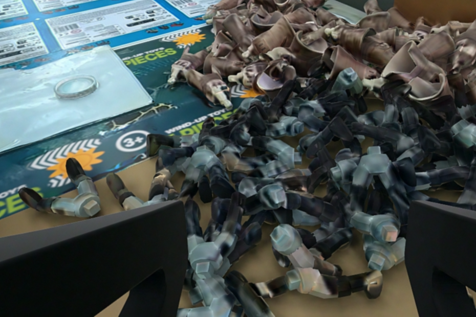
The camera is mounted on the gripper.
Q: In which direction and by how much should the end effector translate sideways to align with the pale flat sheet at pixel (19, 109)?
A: left by 220 mm
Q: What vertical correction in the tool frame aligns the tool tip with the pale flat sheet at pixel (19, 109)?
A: down by 34 mm
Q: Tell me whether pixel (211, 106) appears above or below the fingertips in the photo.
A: above
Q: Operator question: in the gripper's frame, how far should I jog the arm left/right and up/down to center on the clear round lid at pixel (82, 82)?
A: left by 184 mm and down by 19 mm
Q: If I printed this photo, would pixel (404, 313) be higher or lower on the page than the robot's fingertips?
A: lower
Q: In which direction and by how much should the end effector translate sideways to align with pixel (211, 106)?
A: left by 64 mm
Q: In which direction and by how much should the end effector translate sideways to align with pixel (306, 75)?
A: right by 15 mm
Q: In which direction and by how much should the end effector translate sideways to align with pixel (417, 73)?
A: right by 89 mm
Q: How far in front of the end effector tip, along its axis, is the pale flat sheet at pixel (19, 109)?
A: about 239 mm
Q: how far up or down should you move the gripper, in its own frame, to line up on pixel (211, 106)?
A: down by 33 mm
